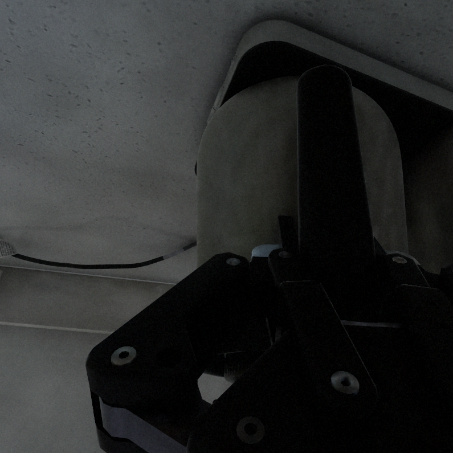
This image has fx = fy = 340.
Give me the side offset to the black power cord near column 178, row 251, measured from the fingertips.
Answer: Roughly 6.1 inches to the left for the black power cord near column 178, row 251.
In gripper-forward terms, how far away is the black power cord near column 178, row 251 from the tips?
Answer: 12.6 inches along the approach axis.
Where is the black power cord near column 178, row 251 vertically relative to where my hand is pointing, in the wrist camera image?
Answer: About 7.2 inches down.
